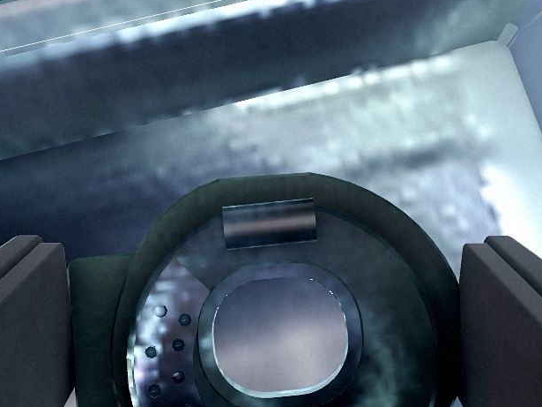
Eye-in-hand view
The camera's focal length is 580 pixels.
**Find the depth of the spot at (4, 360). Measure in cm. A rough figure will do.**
6

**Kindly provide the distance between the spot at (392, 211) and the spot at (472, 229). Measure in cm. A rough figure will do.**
6

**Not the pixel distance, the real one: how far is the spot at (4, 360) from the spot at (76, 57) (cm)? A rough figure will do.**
8

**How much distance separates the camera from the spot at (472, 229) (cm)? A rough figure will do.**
13

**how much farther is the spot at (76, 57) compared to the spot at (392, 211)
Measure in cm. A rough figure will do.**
4

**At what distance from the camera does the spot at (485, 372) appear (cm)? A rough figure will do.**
7

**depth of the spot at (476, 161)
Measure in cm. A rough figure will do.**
14

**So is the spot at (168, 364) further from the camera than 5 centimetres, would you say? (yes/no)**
yes

